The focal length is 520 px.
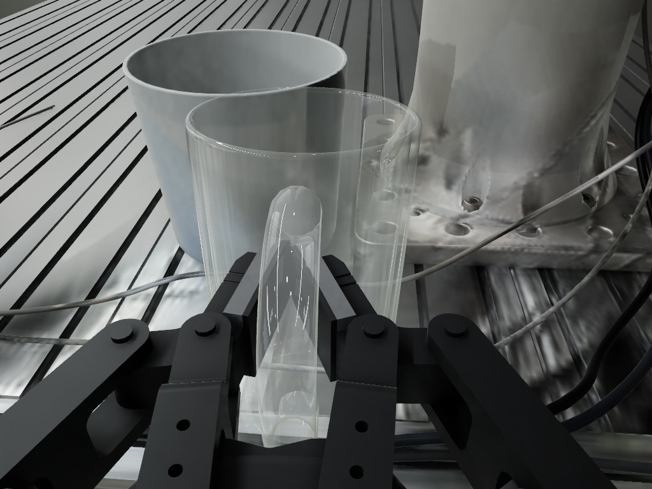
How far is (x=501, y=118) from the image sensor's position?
32.9cm

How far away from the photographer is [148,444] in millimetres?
92

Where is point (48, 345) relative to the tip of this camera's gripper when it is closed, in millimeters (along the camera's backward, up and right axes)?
(-125, -46, -140)

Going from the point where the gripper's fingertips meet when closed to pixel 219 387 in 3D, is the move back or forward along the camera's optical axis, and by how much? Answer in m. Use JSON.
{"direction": "back", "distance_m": 0.058}

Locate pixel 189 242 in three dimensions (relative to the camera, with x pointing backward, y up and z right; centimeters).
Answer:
(-33.8, 0.1, -8.8)

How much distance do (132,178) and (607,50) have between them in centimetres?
35.7

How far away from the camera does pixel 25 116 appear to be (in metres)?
0.537

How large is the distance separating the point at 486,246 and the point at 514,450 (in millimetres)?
249

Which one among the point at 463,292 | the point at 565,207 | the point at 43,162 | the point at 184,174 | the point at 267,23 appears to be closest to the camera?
the point at 184,174

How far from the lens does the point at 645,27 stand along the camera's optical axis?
34.4 cm

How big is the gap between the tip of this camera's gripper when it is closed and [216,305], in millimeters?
30

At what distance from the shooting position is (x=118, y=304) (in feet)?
1.026

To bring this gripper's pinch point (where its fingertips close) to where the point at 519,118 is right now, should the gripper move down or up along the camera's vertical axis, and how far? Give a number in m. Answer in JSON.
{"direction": "up", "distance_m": 0.087}

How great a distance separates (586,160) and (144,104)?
0.284 meters

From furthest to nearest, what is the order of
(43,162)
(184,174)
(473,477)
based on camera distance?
(43,162), (184,174), (473,477)

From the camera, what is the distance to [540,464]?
3.72 inches

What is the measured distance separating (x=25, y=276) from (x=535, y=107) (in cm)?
33.6

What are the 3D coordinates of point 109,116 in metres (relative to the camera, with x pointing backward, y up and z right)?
(-0.544, 0.132, -0.224)

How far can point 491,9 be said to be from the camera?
300 millimetres

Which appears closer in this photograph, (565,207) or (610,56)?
(610,56)

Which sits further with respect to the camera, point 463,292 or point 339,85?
point 463,292

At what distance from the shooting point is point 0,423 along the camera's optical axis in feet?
0.334

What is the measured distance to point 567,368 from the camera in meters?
0.274

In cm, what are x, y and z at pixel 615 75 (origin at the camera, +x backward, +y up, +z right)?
(-33.1, 10.7, 18.3)

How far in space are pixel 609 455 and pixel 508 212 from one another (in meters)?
0.161

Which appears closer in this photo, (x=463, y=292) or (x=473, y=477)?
(x=473, y=477)

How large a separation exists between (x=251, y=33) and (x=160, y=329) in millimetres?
211
